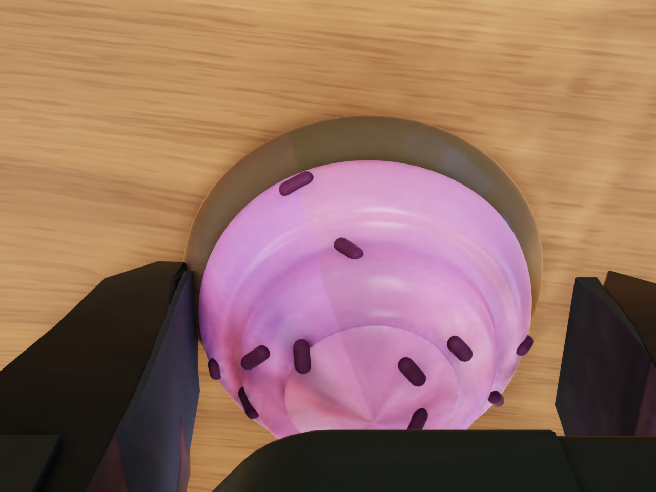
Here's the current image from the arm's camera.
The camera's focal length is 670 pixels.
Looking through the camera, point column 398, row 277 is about 7.3 cm away.
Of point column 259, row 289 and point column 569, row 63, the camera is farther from point column 569, row 63.
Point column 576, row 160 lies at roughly 11.2 cm from the camera.
